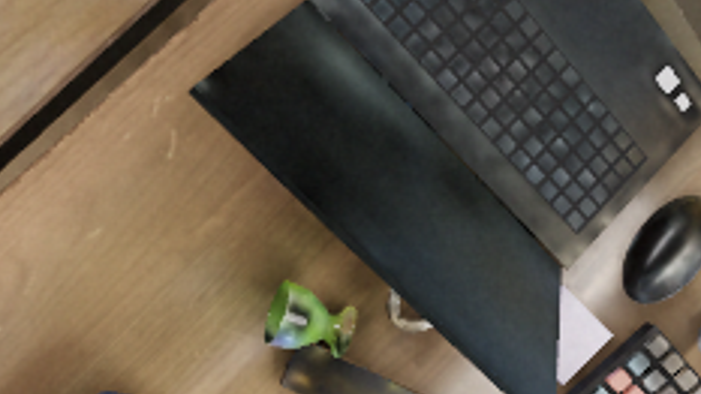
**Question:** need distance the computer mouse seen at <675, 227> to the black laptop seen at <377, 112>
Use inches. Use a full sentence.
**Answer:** A string stretched from the computer mouse seen at <675, 227> to the black laptop seen at <377, 112> would measure 11.2 in.

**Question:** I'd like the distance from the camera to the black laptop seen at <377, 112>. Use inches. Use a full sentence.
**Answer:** From where the picture was taken, the black laptop seen at <377, 112> is about 24.3 in away.

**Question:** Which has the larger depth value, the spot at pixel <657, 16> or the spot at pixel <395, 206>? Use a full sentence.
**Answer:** Depth comparison of the spot at pixel <657, 16> and the spot at pixel <395, 206>: the farther is the spot at pixel <657, 16>.

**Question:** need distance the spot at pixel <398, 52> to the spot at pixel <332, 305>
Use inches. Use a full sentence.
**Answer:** The spot at pixel <332, 305> lies at a distance from the spot at pixel <398, 52> of about 8.0 in.

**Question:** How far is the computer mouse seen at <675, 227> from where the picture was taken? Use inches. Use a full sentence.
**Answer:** Along the camera's viewing axis, the computer mouse seen at <675, 227> is 27.5 in out.

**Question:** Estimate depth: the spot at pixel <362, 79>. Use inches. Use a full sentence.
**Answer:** In camera coordinates, the spot at pixel <362, 79> has a depth of 25.0 in.

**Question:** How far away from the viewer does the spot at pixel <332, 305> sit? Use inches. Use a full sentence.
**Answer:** The camera is separated from the spot at pixel <332, 305> by 26.6 in.

